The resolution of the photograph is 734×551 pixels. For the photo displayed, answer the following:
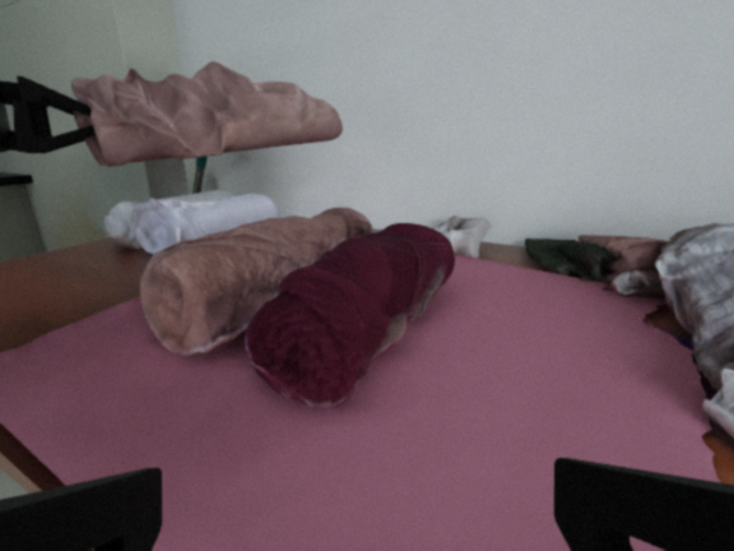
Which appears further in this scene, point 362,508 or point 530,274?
point 530,274

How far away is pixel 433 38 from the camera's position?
766 mm

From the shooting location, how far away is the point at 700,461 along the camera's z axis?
0.277 meters

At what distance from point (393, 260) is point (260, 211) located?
1.781ft

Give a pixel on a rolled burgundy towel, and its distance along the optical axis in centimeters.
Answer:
[372,276], 37.2 centimeters

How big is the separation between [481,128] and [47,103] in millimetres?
718

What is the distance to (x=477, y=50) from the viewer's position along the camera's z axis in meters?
0.741

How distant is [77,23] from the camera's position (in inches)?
37.59

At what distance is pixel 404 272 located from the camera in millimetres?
419

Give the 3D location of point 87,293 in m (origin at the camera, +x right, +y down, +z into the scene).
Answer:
(-0.430, 0.028, 0.540)

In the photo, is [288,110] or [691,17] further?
[691,17]

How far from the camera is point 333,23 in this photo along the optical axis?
842 mm

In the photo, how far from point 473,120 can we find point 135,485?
0.843 metres

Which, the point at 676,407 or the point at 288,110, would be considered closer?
the point at 676,407

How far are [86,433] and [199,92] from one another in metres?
0.369

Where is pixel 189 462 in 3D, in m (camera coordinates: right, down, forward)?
(-0.127, 0.132, 0.255)

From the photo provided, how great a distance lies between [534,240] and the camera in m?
0.768

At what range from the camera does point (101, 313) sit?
1.526 ft
